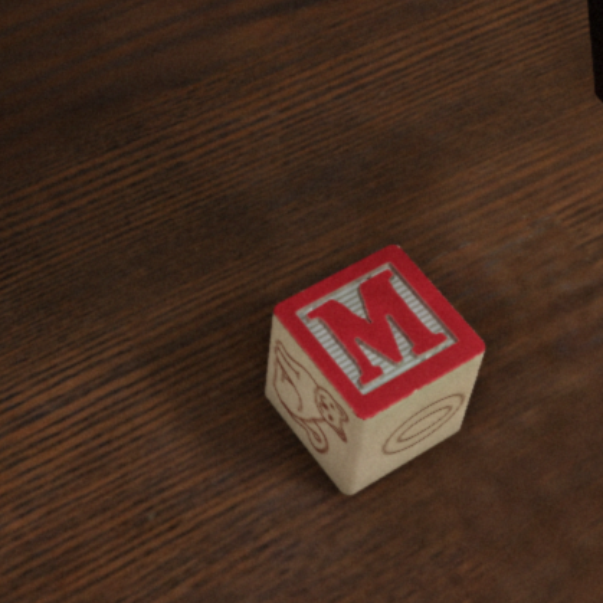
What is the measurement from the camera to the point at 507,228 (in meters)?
0.336

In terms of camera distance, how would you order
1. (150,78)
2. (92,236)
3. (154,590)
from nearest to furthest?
(154,590)
(92,236)
(150,78)

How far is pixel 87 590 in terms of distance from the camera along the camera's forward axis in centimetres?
27.8

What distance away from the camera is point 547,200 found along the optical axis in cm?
34.1

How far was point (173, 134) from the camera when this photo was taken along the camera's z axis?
34.4cm

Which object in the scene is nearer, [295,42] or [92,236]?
[92,236]

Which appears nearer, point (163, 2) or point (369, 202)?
point (369, 202)

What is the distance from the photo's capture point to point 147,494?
0.953 ft

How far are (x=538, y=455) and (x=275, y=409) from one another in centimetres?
5.4

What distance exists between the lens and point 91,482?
0.291 meters

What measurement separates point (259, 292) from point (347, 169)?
41 millimetres

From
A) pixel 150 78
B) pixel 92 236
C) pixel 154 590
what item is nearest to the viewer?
pixel 154 590

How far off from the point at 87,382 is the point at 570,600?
0.106 meters

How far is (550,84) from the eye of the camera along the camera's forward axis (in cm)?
36.3

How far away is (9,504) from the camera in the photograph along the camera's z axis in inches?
11.31

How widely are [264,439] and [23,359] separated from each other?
0.171ft

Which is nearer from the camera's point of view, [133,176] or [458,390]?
[458,390]

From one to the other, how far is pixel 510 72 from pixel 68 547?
0.161 m

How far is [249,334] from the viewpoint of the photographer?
1.030 ft

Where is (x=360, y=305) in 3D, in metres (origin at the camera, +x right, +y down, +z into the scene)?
(0.011, 0.001, 0.284)

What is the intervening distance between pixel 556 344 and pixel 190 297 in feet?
0.258

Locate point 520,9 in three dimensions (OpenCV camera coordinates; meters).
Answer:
(0.055, -0.073, 0.377)

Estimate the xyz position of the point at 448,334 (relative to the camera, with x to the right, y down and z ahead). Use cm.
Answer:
(2.8, 0.6, 28.2)
